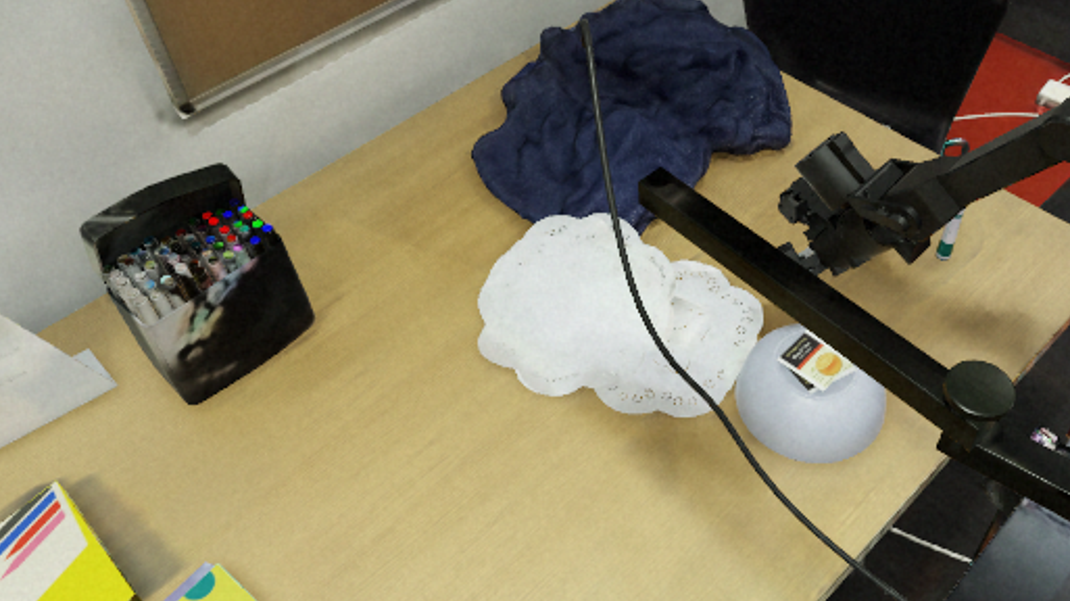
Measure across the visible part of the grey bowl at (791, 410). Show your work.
Physical span ~ 16.1 cm
Edge pixels: (746, 358), (866, 448)
Span in the image = sqrt((866 - 746)**2 + (448 - 358)**2) = 150 px
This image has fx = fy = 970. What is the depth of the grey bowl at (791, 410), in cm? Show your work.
Distance from the camera = focal length * physical span / span in the image = 970 * 16.1 / 150 = 104.1 cm
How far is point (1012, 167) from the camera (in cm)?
81.4
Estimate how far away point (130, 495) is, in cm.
107.8
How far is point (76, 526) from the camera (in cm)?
102.5
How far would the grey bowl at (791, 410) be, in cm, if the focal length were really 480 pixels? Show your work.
Distance from the camera = focal length * physical span / span in the image = 480 * 16.1 / 150 = 51.5 cm
